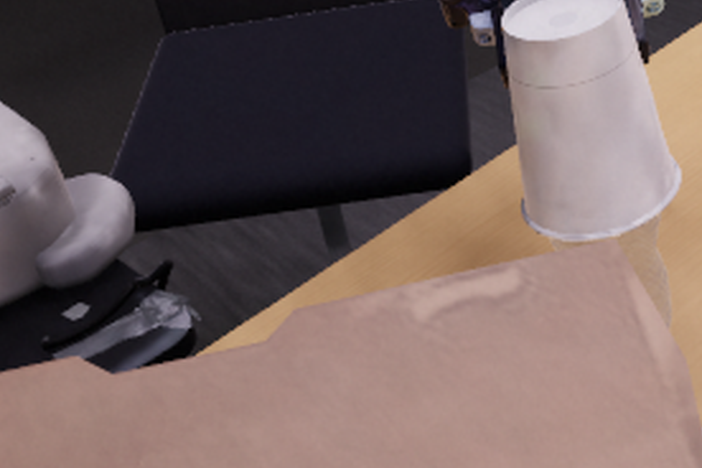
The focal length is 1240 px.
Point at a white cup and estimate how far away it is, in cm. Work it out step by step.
Position in the image: (558, 52)
Endpoints: (514, 118), (653, 103)
Apparent size = sqrt((653 - 514)**2 + (118 - 103)**2) = 140 px
Physical size ~ 7.0 cm
Distance = focal length * physical size / apparent size = 1240 * 7.0 / 140 = 62.0 cm
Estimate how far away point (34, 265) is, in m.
0.843
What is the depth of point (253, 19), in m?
1.829
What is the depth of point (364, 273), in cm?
81.5
